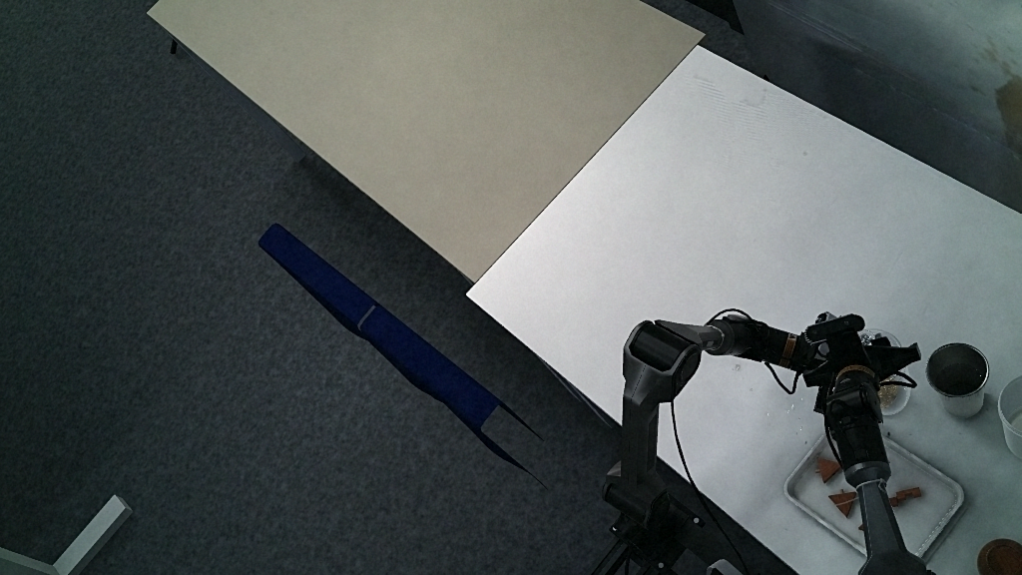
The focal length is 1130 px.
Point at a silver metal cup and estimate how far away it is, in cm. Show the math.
Location: (955, 381)
Opposite edges: (937, 392), (987, 362)
Span in pixels = √((987 - 937)² + (392 - 362)²) = 58 px
True span ≈ 8.7 cm
Distance = focal length × true span / span in pixels = 1130 × 8.7 / 58 = 169.5 cm
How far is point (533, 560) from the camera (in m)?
2.764
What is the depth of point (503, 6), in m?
2.630
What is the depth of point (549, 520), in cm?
279.5
